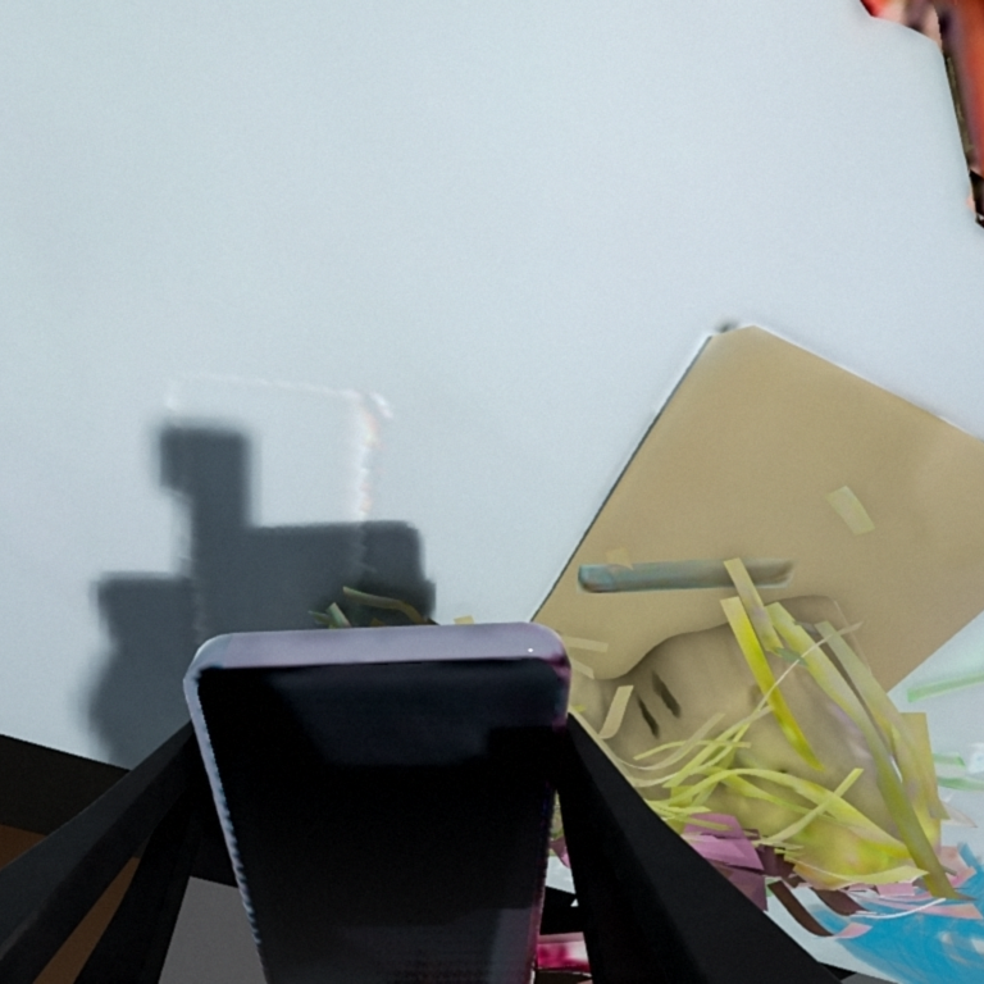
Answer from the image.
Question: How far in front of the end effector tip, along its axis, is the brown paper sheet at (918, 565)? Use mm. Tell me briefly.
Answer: Looks like 87 mm.

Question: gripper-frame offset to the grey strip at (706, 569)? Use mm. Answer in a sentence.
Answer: It's 123 mm to the right, 17 mm down and 89 mm forward in the gripper's frame.

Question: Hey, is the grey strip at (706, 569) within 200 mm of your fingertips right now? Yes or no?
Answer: Yes.

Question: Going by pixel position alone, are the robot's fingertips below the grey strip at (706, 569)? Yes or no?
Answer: Yes.

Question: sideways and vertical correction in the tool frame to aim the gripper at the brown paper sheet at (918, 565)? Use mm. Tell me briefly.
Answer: Go 207 mm to the right and 14 mm down.

